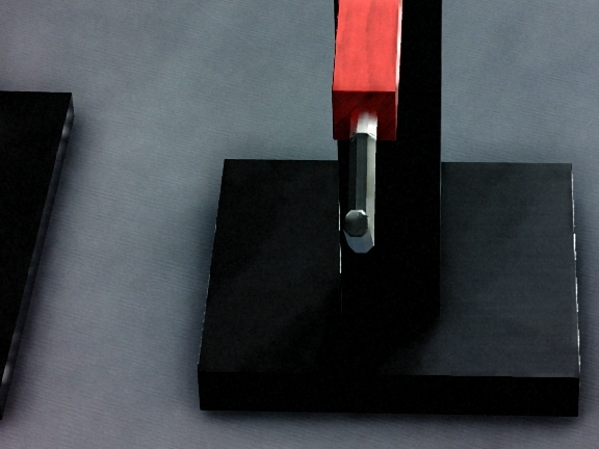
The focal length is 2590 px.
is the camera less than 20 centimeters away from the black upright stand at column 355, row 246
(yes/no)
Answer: No
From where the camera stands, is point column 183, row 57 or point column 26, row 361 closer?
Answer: Point column 26, row 361
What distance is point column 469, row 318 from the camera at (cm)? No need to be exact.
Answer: 58 centimeters
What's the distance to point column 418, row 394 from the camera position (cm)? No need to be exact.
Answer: 57 centimeters
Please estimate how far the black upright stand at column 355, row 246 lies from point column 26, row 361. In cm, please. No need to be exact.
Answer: 21 centimeters
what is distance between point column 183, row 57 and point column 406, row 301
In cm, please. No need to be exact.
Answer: 13 centimeters
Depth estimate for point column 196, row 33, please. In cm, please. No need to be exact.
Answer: 69 centimeters
